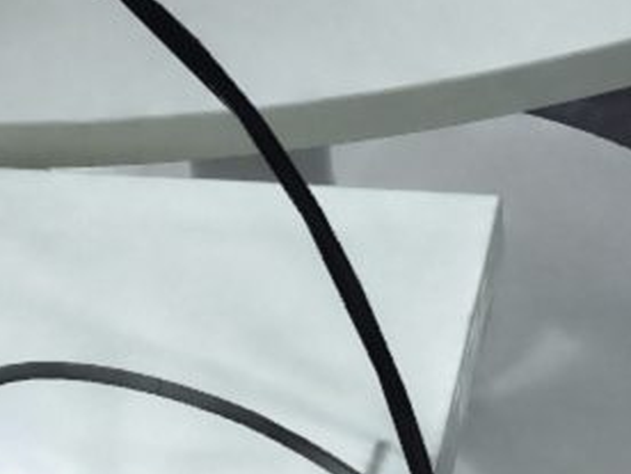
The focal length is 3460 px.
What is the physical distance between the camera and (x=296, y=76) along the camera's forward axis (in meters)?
1.259

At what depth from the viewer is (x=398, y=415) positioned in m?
1.009

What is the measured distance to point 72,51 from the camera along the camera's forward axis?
4.201 ft

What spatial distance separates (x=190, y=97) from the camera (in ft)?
4.114

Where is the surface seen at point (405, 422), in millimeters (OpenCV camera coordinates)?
(26, 54, 1008)

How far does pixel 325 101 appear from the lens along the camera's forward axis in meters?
1.248

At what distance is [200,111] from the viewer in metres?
1.247

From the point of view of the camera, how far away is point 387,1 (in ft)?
4.231

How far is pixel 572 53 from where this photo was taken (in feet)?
4.126

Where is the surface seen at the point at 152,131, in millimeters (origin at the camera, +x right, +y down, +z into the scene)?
(-59, -38, 1251)

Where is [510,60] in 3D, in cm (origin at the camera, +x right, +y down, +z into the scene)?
(7.1, -6.4, 125.6)

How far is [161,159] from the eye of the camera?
4.132 feet
